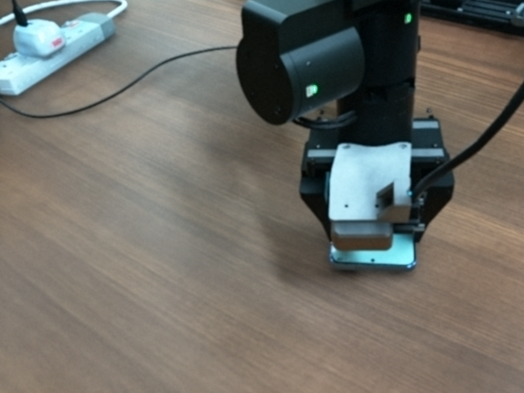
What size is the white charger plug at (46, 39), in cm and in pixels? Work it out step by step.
True size ≈ 6.7 cm
Opposite edges: (13, 39), (66, 39)
Apparent size = 66 − 13 = 53 px
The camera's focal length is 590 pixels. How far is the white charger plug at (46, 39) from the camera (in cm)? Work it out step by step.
Depth = focal length × true size ÷ apparent size = 590 × 6.7 ÷ 53 = 74.6 cm
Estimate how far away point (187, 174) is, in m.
0.607
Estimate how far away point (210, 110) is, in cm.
70.1
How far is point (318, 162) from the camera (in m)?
0.431
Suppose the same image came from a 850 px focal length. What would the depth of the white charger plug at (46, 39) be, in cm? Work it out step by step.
Depth = focal length × true size ÷ apparent size = 850 × 6.7 ÷ 53 = 107.5 cm
